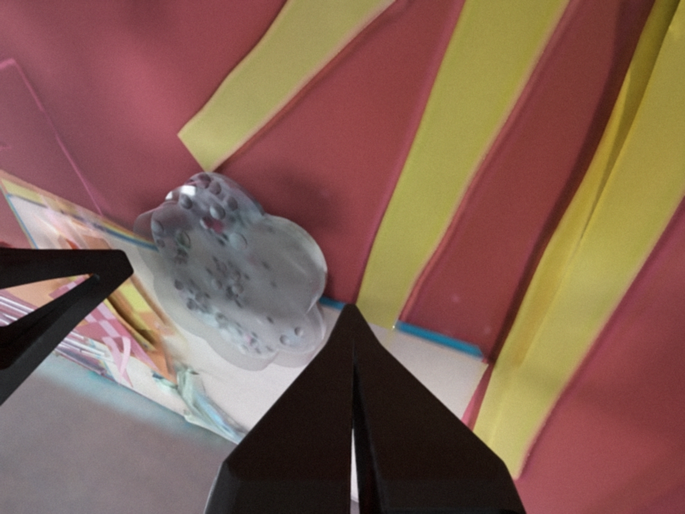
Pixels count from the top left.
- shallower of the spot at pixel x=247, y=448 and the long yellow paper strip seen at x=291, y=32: the spot at pixel x=247, y=448
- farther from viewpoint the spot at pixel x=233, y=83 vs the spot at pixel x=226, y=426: the spot at pixel x=226, y=426
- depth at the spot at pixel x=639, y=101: 6 cm
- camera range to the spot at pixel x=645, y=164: 7 cm
